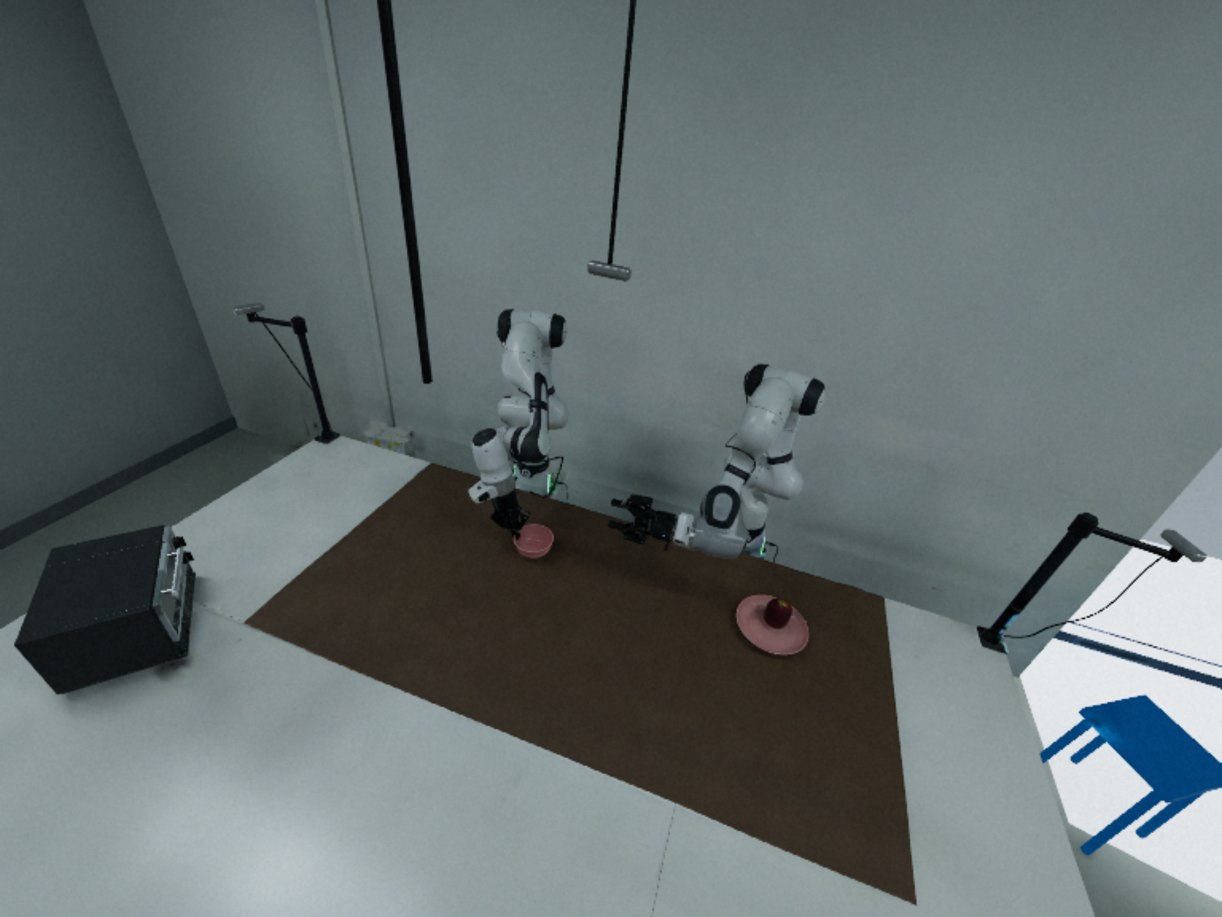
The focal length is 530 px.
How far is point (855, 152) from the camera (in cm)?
156.4
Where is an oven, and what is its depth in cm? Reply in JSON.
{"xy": [140, 589], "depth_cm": 116.5}
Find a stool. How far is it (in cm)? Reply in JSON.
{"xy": [1117, 731], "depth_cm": 167.6}
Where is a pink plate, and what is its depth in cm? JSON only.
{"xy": [762, 639], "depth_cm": 143.7}
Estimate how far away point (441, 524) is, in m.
1.69
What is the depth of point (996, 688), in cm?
139.4
